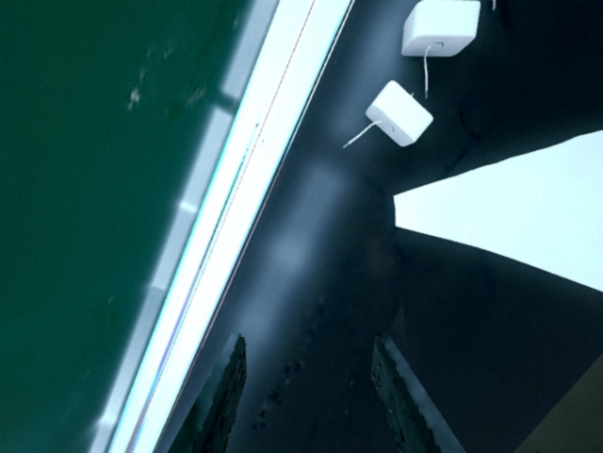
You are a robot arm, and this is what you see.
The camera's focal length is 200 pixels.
ok so the flat white sheet located at (x=563, y=231) and the white box located at (x=429, y=33), which one is further away from the camera in this shot
A) the flat white sheet
B) the white box
A
ok so the surface at (x=182, y=265) and the white belt rail located at (x=303, y=63), which one is further away from the camera in this shot
A) the white belt rail located at (x=303, y=63)
B) the surface at (x=182, y=265)
B
ok so the surface at (x=317, y=391) and the surface at (x=501, y=138), which one is further away from the camera in this shot
A) the surface at (x=501, y=138)
B) the surface at (x=317, y=391)
B
ok so the surface at (x=585, y=283) and the surface at (x=372, y=30), which one is further away from the camera in this shot
A) the surface at (x=372, y=30)
B) the surface at (x=585, y=283)
B
Depth reading at the surface at (x=236, y=218)?
A) 15.9cm
B) 32.1cm
C) 64.7cm
A
what is distance of the surface at (x=337, y=136) to the camera
A) 29.8cm
B) 59.4cm
C) 118.3cm
D) 15.0cm
D
